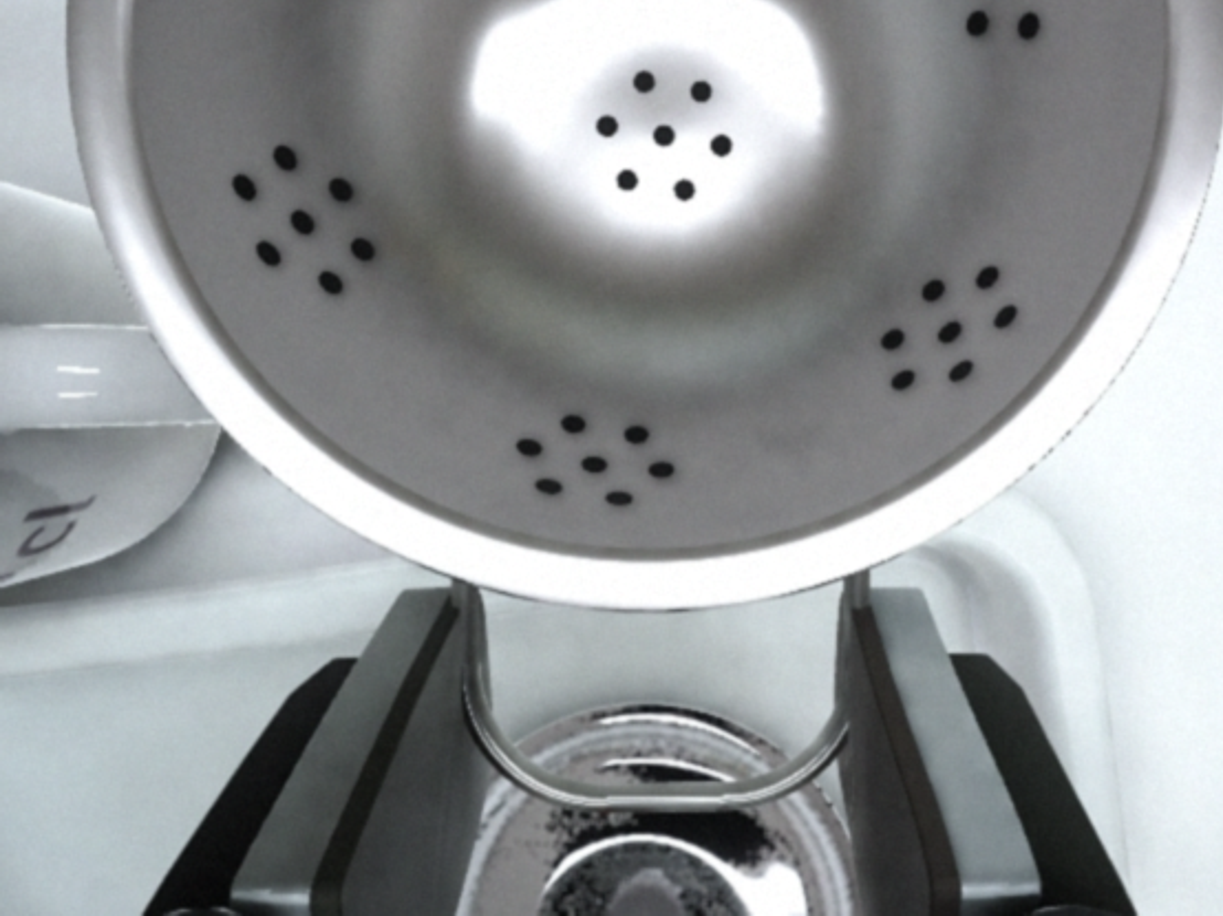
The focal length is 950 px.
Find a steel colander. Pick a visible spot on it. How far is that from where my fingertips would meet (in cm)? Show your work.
Where the fingertips would meet: at (667, 662), depth ≈ 9.4 cm
Steel colander: at (579, 133), depth ≈ 11.5 cm
Forward = object depth − fingertip depth = 11.5 − 9.4 = 2.1 cm
Right of the fingertips ≈ -1.2 cm
Down from the fingertips ≈ -5.8 cm
Distance = √(forward² + right² + down²) = √(2.1² + (-1.2)² + (-5.8)²) = 6.3 cm
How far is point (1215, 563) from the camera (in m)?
0.21
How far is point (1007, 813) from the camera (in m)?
0.06
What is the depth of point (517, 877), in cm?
20.0
